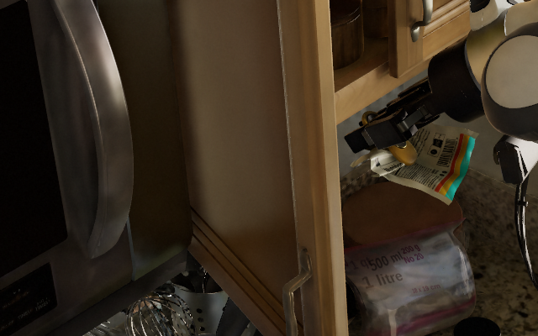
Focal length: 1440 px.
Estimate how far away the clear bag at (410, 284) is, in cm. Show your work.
True span: about 17.1 cm
Edge pixels: (356, 299), (472, 269)
Apparent span = sqrt((472 - 356)^2 + (299 - 269)^2) = 120 px
Depth = focal length * true span / apparent span = 1440 * 17.1 / 120 = 205.2 cm
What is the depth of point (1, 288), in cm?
118.5
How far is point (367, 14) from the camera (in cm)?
167.6
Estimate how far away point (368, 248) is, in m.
2.03
